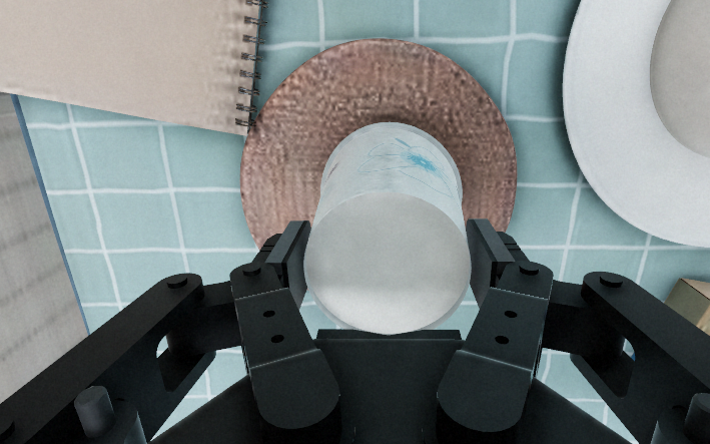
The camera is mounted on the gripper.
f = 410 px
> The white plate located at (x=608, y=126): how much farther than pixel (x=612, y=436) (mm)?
148 millimeters
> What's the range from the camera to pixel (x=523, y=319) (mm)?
81 millimeters
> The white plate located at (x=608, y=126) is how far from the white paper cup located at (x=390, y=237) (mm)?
150 millimeters
